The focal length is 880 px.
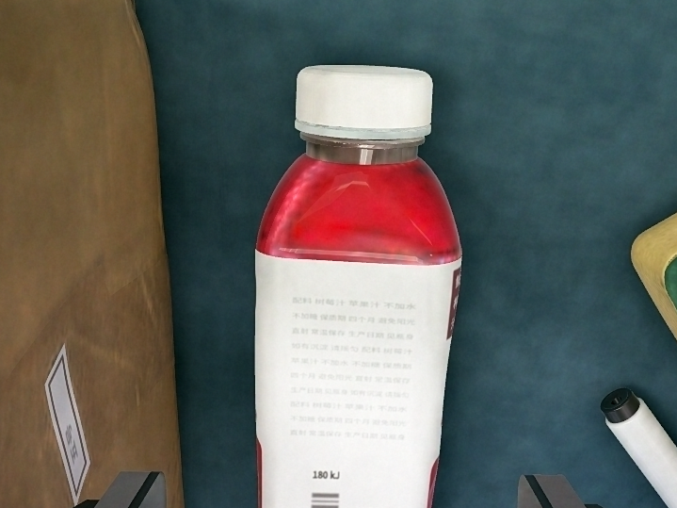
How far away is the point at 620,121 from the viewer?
0.293 m

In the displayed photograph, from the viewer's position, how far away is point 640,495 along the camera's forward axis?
330 mm

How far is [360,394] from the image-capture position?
0.856 ft

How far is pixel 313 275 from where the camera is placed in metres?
0.251

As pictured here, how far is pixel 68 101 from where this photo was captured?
0.216m

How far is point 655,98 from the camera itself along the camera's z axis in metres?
0.290

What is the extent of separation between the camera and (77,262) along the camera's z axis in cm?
22.8

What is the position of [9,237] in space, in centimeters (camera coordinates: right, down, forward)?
(-6.8, -0.4, 18.1)

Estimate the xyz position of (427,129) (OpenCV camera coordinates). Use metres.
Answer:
(0.026, -0.037, 0.259)

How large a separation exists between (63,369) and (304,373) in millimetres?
72

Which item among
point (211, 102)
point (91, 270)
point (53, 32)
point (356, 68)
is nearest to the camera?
point (53, 32)

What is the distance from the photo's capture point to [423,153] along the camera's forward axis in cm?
29.9

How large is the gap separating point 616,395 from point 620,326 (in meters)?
0.025

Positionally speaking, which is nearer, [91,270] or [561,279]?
[91,270]

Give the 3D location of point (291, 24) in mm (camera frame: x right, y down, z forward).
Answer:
(-16, -76, 290)

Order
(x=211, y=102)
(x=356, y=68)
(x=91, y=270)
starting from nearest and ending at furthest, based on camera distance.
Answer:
(x=91, y=270), (x=356, y=68), (x=211, y=102)

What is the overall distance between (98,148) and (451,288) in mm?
107

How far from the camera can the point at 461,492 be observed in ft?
1.094

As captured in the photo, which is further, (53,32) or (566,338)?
(566,338)

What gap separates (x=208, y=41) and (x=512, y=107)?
0.341 feet

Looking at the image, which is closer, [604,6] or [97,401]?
[97,401]

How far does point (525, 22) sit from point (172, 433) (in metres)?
0.190

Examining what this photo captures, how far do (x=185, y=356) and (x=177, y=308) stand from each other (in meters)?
0.019
